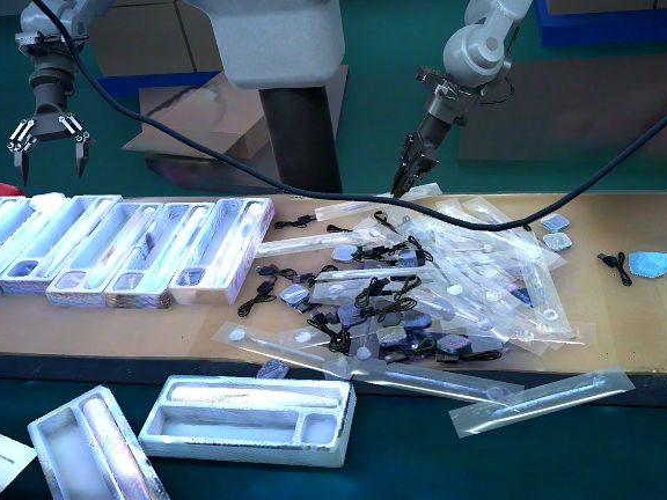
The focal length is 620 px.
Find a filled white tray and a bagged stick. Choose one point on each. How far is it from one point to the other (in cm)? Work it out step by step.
Filled white tray: pixel (235, 228), depth ≈ 111.4 cm
Bagged stick: pixel (415, 270), depth ≈ 94.2 cm
Offset across the image ≈ 32.1 cm
Depth offset = 111.4 - 94.2 = 17.2 cm
Straight-line distance = √(offset across the image² + depth offset²) = √(32.1² + 17.2²) = 36.4 cm
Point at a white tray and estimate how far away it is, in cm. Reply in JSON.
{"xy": [90, 258], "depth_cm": 112.8}
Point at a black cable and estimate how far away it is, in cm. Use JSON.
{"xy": [353, 198], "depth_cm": 64.1}
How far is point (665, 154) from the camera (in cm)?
256.6
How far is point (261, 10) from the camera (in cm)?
103.0
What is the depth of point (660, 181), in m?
2.489
